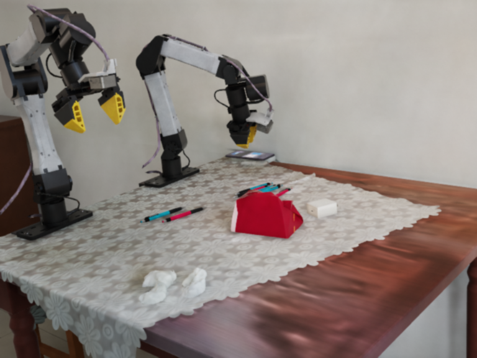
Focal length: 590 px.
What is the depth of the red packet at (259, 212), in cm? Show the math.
Real span ≈ 16.4 cm
Opposite edges: (234, 209), (302, 218)
Apparent span = √((302 − 234)² + (218 − 209)²) = 69 px
Depth = focal length × real span ÷ apparent span = 590 × 16.4 ÷ 69 = 140.2 cm
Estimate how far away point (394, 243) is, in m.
1.268
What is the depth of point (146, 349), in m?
1.134
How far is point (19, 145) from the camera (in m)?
2.892
